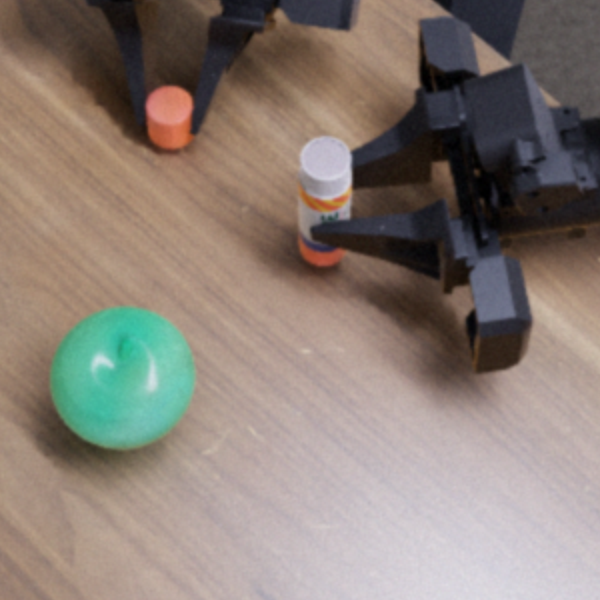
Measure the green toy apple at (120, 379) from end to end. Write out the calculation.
Physical size ~ 6.8 cm
Edge pixels: (72, 428), (173, 326)
Size in the image = sqrt((173 - 72)**2 + (428 - 326)**2) = 144 px
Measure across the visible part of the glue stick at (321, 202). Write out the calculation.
Physical size ~ 2.6 cm
Edge pixels: (298, 202), (350, 202)
Size in the image = 350 - 298 = 52 px
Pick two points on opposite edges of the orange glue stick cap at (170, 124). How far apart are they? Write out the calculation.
Physical size ~ 3.5 cm
Edge pixels: (170, 86), (170, 147)
Size in the image = 147 - 86 = 61 px
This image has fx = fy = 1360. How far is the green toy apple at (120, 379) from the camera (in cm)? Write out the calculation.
Distance = focal length * physical size / size in the image = 1360 * 6.8 / 144 = 64.2 cm
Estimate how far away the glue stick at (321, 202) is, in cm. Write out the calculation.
Distance = focal length * physical size / size in the image = 1360 * 2.6 / 52 = 68.0 cm
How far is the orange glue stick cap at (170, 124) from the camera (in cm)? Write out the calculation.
Distance = focal length * physical size / size in the image = 1360 * 3.5 / 61 = 78.0 cm
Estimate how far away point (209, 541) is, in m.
0.689
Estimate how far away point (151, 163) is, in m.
0.785
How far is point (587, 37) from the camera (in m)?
1.927
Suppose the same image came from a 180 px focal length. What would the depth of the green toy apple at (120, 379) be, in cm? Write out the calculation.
Distance = focal length * physical size / size in the image = 180 * 6.8 / 144 = 8.5 cm
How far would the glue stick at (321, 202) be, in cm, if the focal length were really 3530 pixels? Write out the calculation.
Distance = focal length * physical size / size in the image = 3530 * 2.6 / 52 = 176.5 cm
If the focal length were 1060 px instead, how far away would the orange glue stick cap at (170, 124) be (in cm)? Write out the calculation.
Distance = focal length * physical size / size in the image = 1060 * 3.5 / 61 = 60.8 cm
